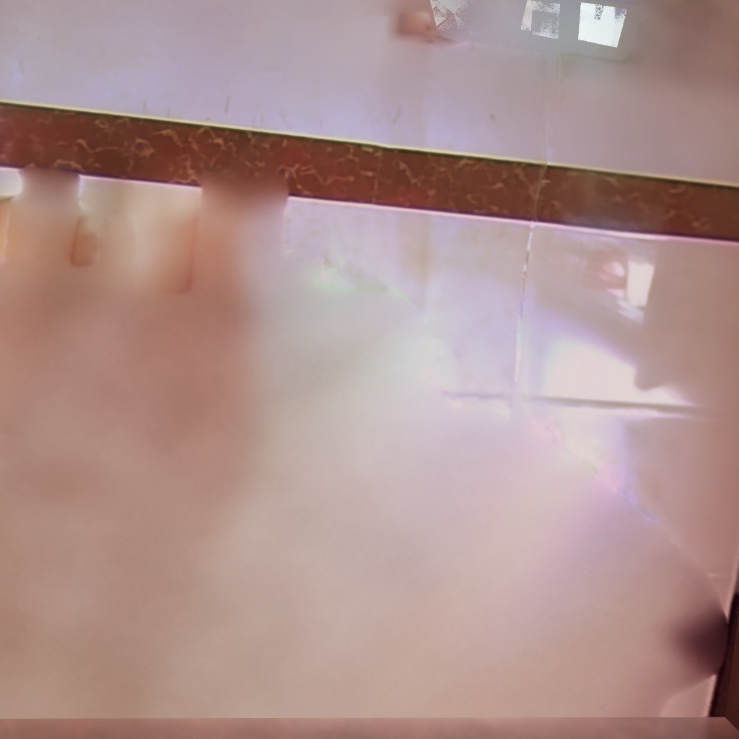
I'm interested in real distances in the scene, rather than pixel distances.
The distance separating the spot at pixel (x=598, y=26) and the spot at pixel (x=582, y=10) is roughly 0.04 m.
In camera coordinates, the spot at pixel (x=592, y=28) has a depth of 2.67 m.
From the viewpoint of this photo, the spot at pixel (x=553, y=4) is 2.64 m away.
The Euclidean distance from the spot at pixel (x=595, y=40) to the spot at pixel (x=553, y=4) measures 0.10 m.
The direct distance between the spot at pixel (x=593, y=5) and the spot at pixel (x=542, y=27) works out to 0.09 m.
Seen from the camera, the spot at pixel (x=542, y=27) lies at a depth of 2.64 m.
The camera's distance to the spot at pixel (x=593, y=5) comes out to 2.66 m.
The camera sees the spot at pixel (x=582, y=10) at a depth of 2.66 m.
